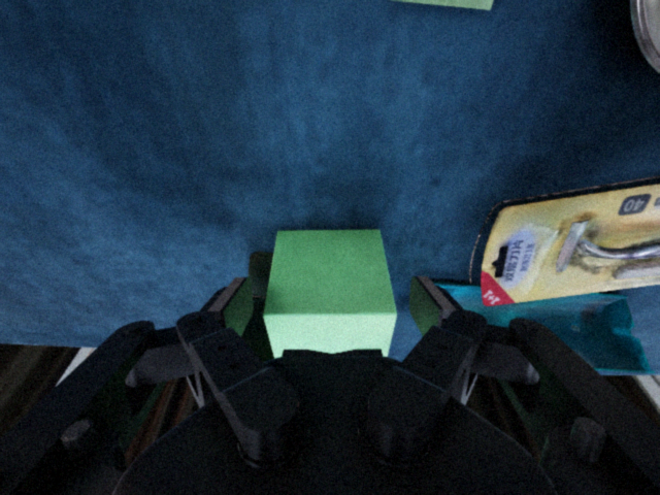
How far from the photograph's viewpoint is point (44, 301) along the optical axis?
260 millimetres

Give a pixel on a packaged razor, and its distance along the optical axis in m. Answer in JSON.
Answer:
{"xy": [619, 241], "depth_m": 0.176}

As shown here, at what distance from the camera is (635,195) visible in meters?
0.154

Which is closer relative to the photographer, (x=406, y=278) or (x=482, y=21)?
(x=482, y=21)

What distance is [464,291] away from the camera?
228 millimetres

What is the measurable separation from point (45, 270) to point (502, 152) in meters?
0.346

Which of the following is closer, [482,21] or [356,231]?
[482,21]

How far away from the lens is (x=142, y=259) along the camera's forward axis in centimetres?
21.2

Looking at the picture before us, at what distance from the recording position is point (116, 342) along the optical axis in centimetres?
8.6

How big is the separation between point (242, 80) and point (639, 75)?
175mm

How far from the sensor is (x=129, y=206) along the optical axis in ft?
0.575

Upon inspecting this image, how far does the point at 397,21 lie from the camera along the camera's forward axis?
10.6cm

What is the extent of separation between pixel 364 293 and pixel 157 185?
0.139m

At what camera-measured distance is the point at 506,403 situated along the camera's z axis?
38.4 cm

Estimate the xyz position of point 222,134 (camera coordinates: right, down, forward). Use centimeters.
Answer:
(-5.6, -5.9, 14.0)

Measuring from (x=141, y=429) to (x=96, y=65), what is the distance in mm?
539

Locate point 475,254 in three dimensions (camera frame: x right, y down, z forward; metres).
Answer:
(0.108, 0.005, 0.200)

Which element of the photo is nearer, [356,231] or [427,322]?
[427,322]
